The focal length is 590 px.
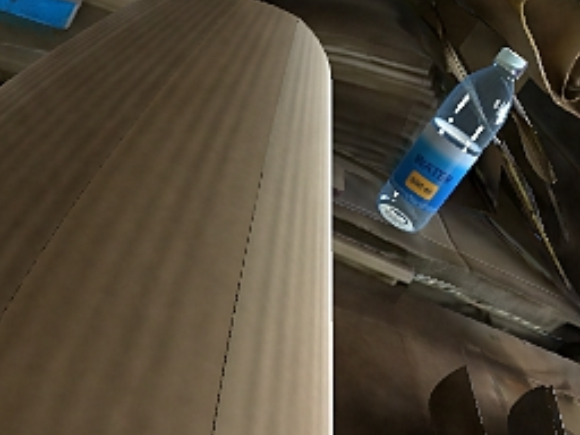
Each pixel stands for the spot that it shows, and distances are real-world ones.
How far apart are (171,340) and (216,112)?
106 mm

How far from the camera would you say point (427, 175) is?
612mm

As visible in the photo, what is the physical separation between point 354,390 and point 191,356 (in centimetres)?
40.9

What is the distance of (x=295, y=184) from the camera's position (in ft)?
0.61

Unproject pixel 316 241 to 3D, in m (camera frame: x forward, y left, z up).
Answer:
(0.180, -0.008, -0.007)

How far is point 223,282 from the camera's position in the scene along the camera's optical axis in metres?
0.12

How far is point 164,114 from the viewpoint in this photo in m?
0.18

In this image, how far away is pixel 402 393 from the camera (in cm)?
51.2

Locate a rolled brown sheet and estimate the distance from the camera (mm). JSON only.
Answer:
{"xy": [569, 60], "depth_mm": 597}

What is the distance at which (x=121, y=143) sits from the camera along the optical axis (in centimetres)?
15.2

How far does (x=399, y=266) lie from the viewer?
2.012 ft

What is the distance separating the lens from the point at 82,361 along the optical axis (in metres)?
0.09

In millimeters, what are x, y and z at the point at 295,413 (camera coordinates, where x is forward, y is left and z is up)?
(113, -1, -39)
